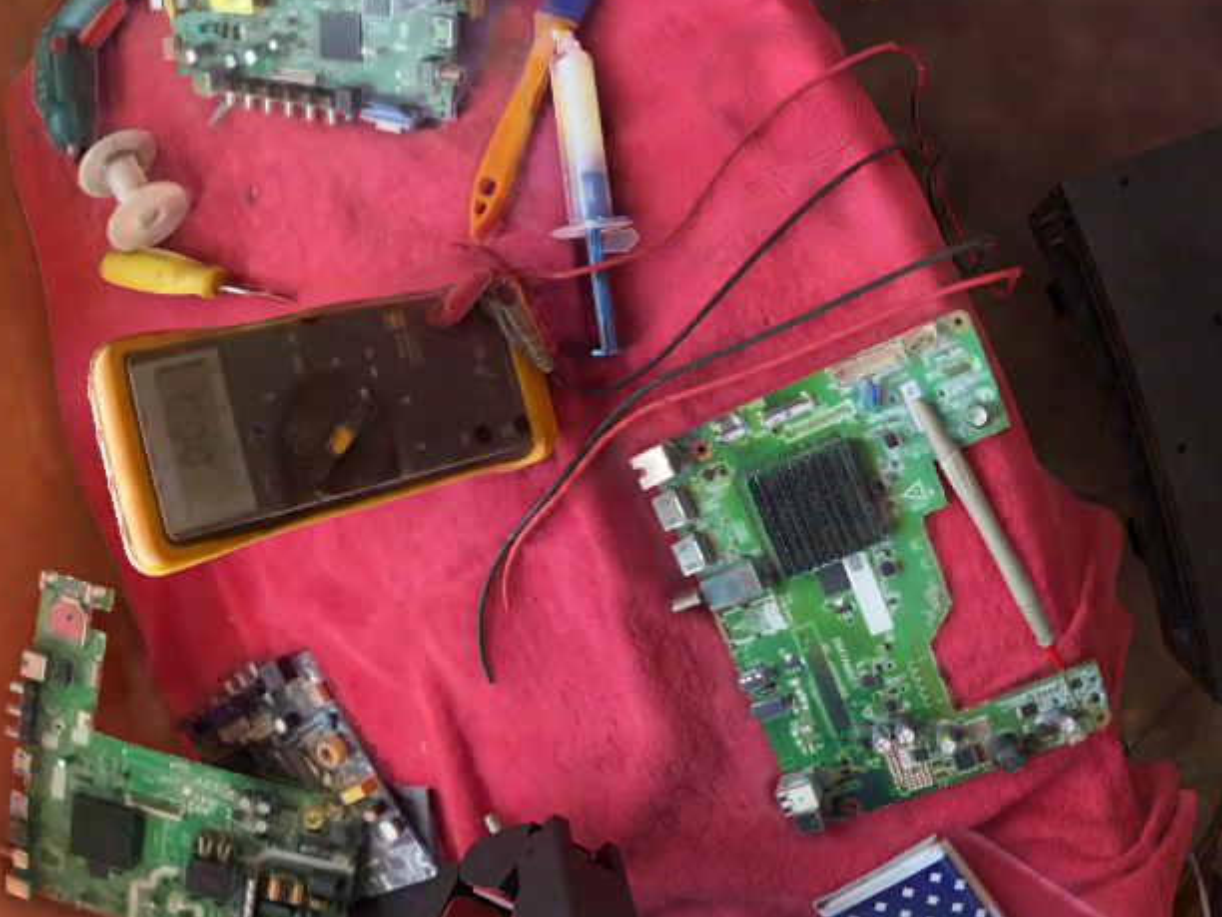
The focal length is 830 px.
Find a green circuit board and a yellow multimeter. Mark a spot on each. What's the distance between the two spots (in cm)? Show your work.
Green circuit board: at (821, 654), depth ≈ 35.7 cm
Yellow multimeter: at (420, 382), depth ≈ 32.6 cm
Difference across the image ≈ 20.5 cm
Depth difference = 35.7 − 32.6 = 3.1 cm
Distance = √(difference across the image² + depth difference²) = √(20.5² + 3.1²) = 20.7 cm
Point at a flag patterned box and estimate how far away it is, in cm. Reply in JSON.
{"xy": [945, 906], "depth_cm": 33.6}
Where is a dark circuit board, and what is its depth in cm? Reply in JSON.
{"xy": [266, 716], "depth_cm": 47.2}
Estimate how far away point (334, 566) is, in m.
0.436
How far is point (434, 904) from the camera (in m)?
0.383
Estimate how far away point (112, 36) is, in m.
0.442
